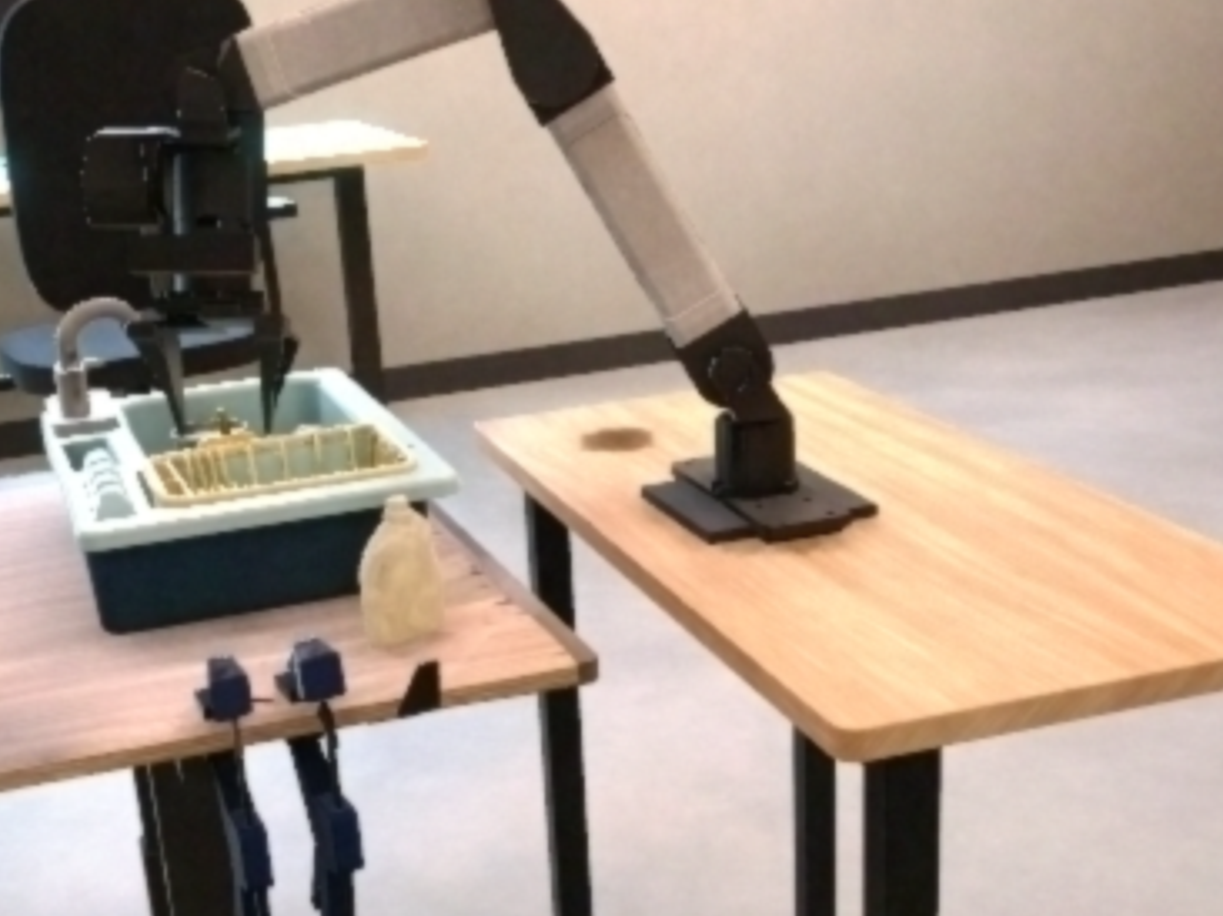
- the white bottle size along longest axis: 9.6cm
- distant one of the blue clamp located at (302, 676), the yellow dish rack: The yellow dish rack
- the white bottle z-depth: 115.3cm
